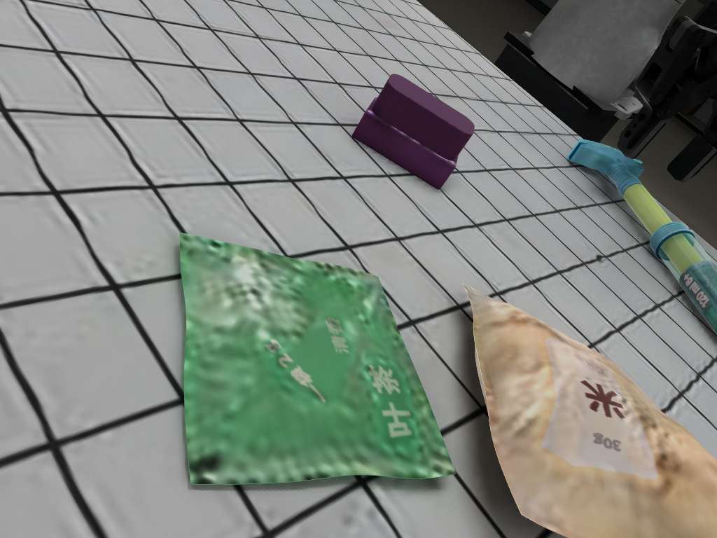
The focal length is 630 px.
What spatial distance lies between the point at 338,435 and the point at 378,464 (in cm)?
1.6

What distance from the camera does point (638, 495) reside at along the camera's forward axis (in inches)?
7.94

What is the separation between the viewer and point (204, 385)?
19.4 centimetres

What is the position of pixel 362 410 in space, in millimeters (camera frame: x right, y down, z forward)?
(1, 48, 211)

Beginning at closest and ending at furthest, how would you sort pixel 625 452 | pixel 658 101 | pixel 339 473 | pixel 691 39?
pixel 339 473, pixel 625 452, pixel 691 39, pixel 658 101

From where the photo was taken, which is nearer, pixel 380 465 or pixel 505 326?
pixel 380 465

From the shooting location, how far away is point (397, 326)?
0.257 m

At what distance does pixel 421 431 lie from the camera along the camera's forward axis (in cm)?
22.0

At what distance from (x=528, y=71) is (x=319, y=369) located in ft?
2.314

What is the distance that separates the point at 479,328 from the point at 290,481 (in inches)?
4.56

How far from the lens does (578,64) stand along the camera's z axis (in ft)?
2.564

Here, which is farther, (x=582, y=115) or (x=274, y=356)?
(x=582, y=115)

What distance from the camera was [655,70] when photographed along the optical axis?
0.480 meters

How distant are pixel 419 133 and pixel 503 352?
16.7 centimetres

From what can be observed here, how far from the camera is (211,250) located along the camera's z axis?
0.779 ft

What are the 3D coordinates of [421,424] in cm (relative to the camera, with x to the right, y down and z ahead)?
(2.2, 5.5, 22.2)

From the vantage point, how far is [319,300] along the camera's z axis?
24.1 cm
